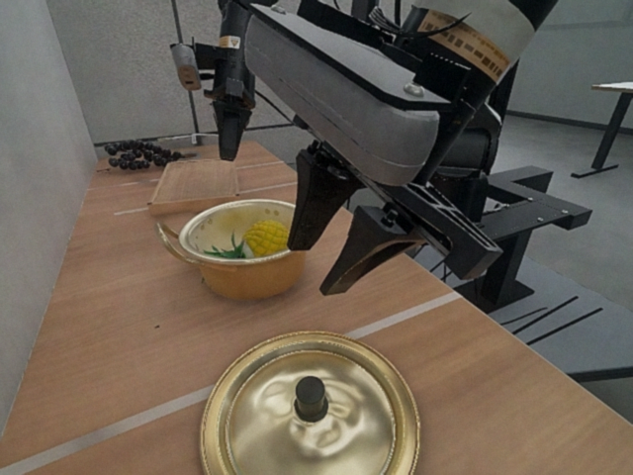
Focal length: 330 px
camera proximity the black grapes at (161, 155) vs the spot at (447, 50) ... the spot at (447, 50)
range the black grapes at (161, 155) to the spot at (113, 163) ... 109mm
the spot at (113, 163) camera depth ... 784mm
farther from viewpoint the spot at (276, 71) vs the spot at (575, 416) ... the spot at (575, 416)
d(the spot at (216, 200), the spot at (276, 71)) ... 491mm
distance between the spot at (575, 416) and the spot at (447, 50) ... 296mm
